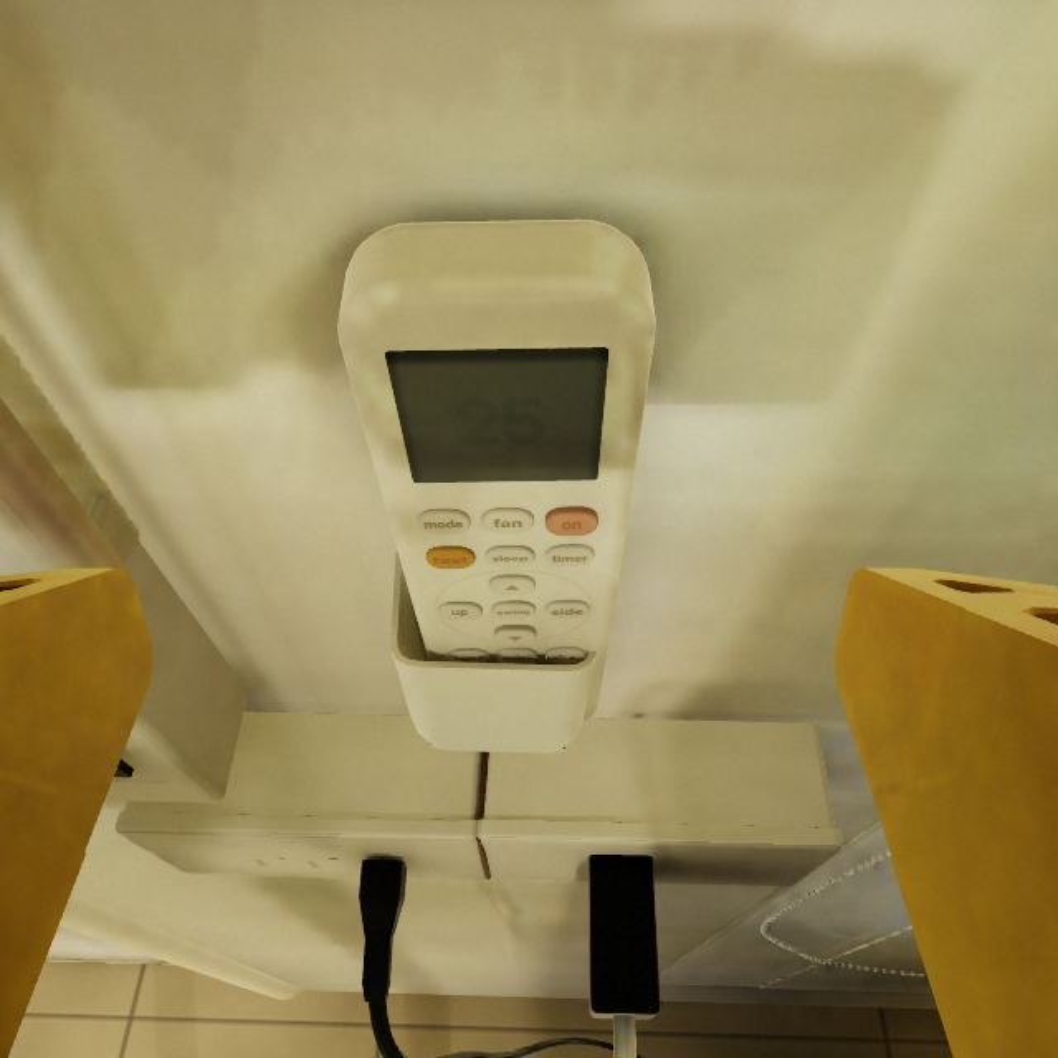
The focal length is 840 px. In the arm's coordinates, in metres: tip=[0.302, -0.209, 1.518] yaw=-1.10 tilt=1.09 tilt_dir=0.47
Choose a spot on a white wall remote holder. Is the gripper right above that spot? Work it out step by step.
White wall remote holder: at (533, 691)
Where the gripper would land: (523, 1046)
Error right in the picture ≈ 0.007 m
Error up in the picture ≈ 0.040 m
Picture right, in the arm's axes = (cos(yaw), sin(yaw)) = (cos(-1.10), sin(-1.10)) = (0.454, -0.891)
Picture up, in the arm's axes = (-sin(yaw), cos(yaw)) = (0.891, 0.454)
Move = error right × picture right + error up × picture up = 0.007 × (0.454, -0.891) + 0.040 × (0.891, 0.454) = (0.039, 0.012) m
New position = tip + move = (0.302, -0.209) + (0.039, 0.012) = (0.341, -0.197) m
Distance to move = √(0.039² + 0.012²) = 0.041 m
Lined up (within 0.02 m)? 0.041 ≥ 0.02, so no
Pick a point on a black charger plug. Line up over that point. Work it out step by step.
Black charger plug: at (615, 997)
Where the gripper would land: (523, 1046)
Error right in the picture ≈ 0.033 m
Error up in the picture ≈ -0.021 m (as if seen from straight overhead; perspective puts the point's pixel above the landing spot)
Picture right, in the arm's axes = (cos(yaw), sin(yaw)) = (cos(-1.10), sin(-1.10)) = (0.454, -0.891)
Picture up, in the arm's axes = (-sin(yaw), cos(yaw)) = (0.891, 0.454)
Move = error right × picture right + error up × picture up = 0.033 × (0.454, -0.891) + (-0.021) × (0.891, 0.454) = (-0.004, -0.039) m
New position = tip + move = (0.302, -0.209) + (-0.004, -0.039) = (0.298, -0.248) m
Distance to move = √((-0.004)² + (-0.039)²) = 0.039 m
Already lined up (within 0.02 m)? 0.039 ≥ 0.02, so no
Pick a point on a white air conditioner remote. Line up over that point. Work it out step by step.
White air conditioner remote: at (524, 478)
Where the gripper would land: (523, 1046)
Error right in the picture ≈ 0.005 m
Error up in the picture ≈ 0.045 m
Picture right, in the arm's axes = (cos(yaw), sin(yaw)) = (cos(-1.10), sin(-1.10)) = (0.454, -0.891)
Picture up, in the arm's axes = (-sin(yaw), cos(yaw)) = (0.891, 0.454)
Move = error right × picture right + error up × picture up = 0.005 × (0.454, -0.891) + 0.045 × (0.891, 0.454) = (0.042, 0.016) m
New position = tip + move = (0.302, -0.209) + (0.042, 0.016) = (0.344, -0.193) m
Distance to move = √(0.042² + 0.016²) = 0.045 m
Already lined up (within 0.02 m)? 0.045 ≥ 0.02, so no
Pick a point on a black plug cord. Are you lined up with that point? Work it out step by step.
Black plug cord: at (389, 886)
Where the gripper would land: (523, 1046)
Error right in the picture ≈ -0.044 m
Error up in the picture ≈ 0.015 m
Picture right, in the arm's axes = (cos(yaw), sin(yaw)) = (cos(-1.10), sin(-1.10)) = (0.454, -0.891)
Picture up, in the arm's axes = (-sin(yaw), cos(yaw)) = (0.891, 0.454)
Move = error right × picture right + error up × picture up = -0.044 × (0.454, -0.891) + 0.015 × (0.891, 0.454) = (-0.007, 0.046) m
New position = tip + move = (0.302, -0.209) + (-0.007, 0.046) = (0.295, -0.163) m
Distance to move = √((-0.007)² + 0.046²) = 0.047 m
Lined up (within 0.02 m)? 0.047 ≥ 0.02, so no
